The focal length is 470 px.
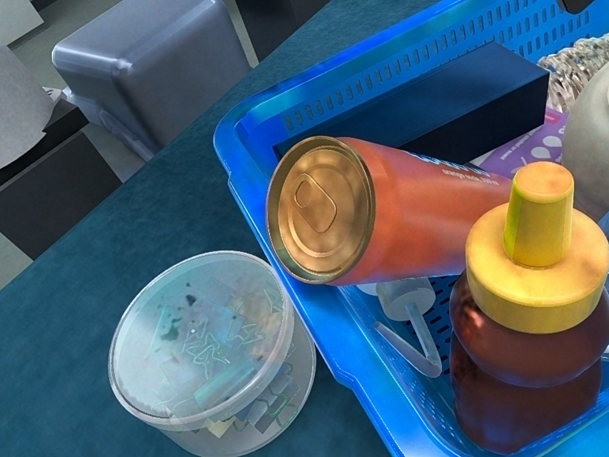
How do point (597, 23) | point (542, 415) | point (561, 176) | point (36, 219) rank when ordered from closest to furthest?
point (561, 176)
point (542, 415)
point (597, 23)
point (36, 219)

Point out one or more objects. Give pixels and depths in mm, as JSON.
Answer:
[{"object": "orange can", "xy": [347, 235], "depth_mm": 163}]

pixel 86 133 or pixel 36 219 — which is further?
pixel 86 133

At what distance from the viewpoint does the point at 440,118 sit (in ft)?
0.869

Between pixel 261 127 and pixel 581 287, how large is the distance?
220mm

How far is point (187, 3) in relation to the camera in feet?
2.191

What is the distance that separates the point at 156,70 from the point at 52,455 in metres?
0.482

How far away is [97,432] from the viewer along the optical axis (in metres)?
0.300

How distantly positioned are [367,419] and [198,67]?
56.6 cm

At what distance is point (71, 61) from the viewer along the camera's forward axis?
2.199ft

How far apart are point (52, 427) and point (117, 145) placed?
1.650 ft

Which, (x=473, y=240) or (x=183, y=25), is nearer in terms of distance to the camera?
(x=473, y=240)

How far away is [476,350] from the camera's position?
0.161 m

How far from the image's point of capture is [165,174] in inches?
18.24

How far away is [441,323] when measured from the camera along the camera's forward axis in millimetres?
278

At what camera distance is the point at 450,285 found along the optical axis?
0.297m

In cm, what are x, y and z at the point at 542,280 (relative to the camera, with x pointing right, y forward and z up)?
(6.9, 13.4, -1.5)

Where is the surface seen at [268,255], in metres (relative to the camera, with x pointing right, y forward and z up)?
(-0.016, 0.214, -0.012)
